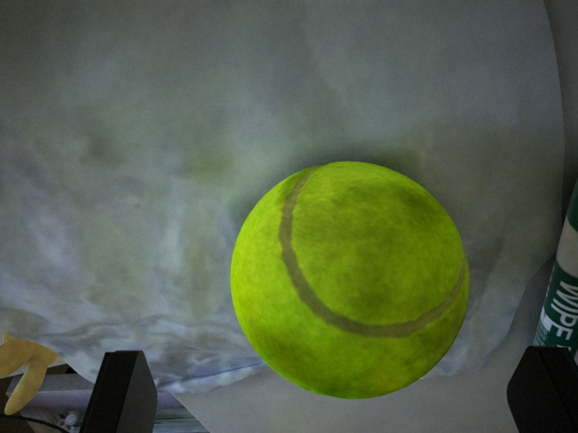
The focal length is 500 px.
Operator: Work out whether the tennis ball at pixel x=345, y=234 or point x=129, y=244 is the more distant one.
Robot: point x=129, y=244
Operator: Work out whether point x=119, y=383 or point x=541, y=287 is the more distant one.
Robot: point x=541, y=287
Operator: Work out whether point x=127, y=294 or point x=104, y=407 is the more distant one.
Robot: point x=127, y=294
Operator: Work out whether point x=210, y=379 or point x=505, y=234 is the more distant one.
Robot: point x=210, y=379
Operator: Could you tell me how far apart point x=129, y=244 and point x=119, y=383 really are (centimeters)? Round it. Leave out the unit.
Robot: 7
